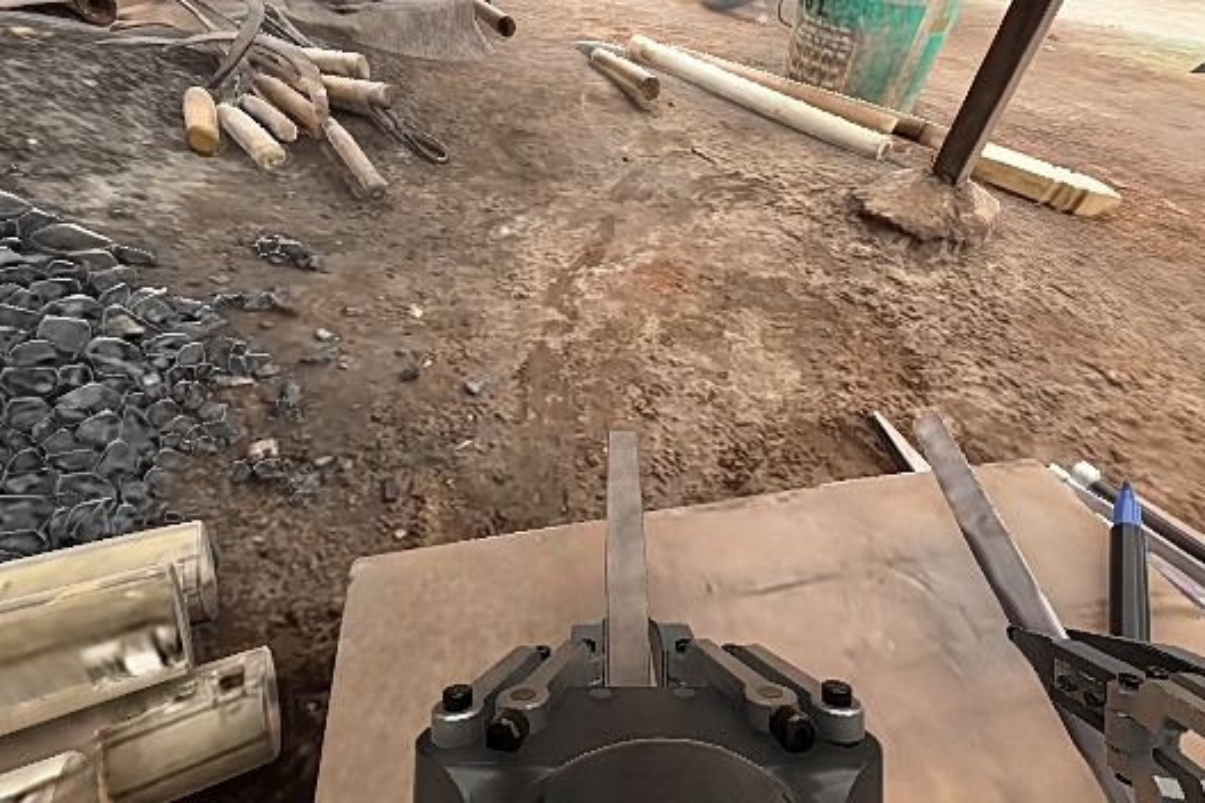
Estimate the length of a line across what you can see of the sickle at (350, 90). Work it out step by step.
True size: about 9.4 cm
Opposite edges: (324, 87), (392, 97)
Size in pixels = sqrt((392 - 324)^2 + (97 - 87)^2) = 69 px
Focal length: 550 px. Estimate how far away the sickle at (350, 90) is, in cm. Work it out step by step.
Distance from the camera = focal length * true size / size in pixels = 550 * 9.4 / 69 = 74.9 cm
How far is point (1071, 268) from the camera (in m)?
0.75
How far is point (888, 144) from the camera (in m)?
0.93
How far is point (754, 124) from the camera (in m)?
1.04
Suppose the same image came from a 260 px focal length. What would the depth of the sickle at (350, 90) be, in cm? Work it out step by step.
Distance from the camera = focal length * true size / size in pixels = 260 * 9.4 / 69 = 35.4 cm
